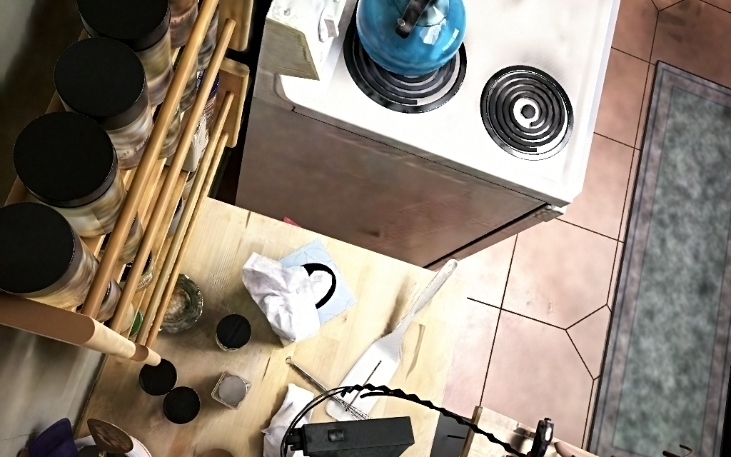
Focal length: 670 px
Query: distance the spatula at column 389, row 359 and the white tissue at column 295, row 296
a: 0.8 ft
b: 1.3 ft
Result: a
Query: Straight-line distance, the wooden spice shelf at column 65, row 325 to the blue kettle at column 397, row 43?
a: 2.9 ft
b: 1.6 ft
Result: a
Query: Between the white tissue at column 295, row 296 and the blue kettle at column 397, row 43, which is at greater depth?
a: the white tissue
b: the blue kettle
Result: b
